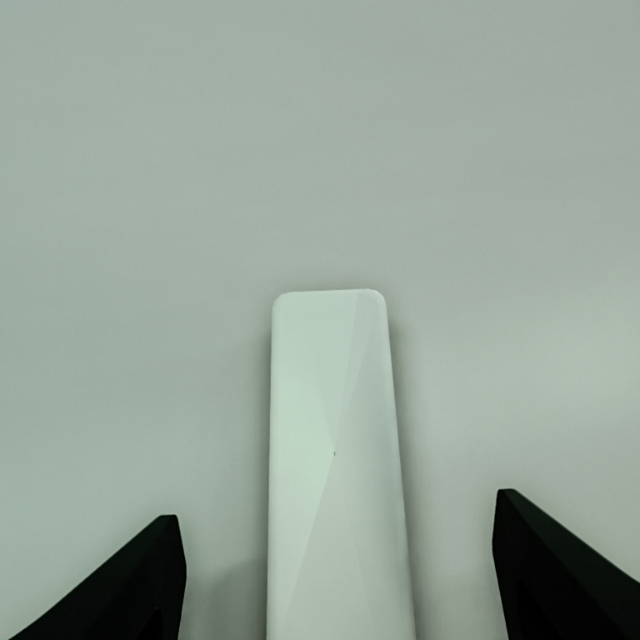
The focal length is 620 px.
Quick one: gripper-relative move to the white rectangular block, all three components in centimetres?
0.2 cm right / 0.5 cm up / 1.2 cm forward
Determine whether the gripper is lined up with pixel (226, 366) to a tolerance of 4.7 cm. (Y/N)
Y
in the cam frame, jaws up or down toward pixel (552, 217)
Up
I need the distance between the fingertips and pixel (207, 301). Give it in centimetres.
6.6 cm
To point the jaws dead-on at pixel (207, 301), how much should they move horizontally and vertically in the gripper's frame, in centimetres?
3.1 cm left / 1.9 cm up
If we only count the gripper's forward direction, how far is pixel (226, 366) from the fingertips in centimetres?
4.1 cm
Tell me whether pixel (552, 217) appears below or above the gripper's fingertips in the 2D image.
Above
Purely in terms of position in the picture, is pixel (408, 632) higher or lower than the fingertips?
Lower
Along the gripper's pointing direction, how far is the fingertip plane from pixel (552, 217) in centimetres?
7.4 cm
